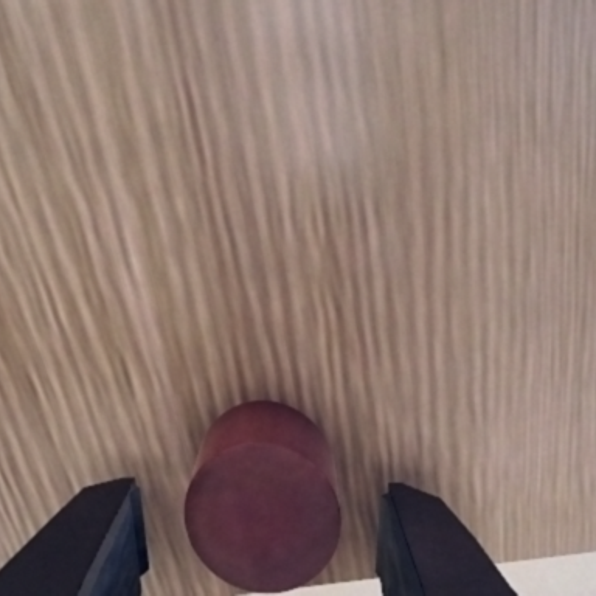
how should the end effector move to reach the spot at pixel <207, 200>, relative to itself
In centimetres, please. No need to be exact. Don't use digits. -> Left: one centimetre, up: seven centimetres and forward: one centimetre.
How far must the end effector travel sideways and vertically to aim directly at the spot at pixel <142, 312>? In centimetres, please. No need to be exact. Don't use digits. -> Left: three centimetres and up: four centimetres.
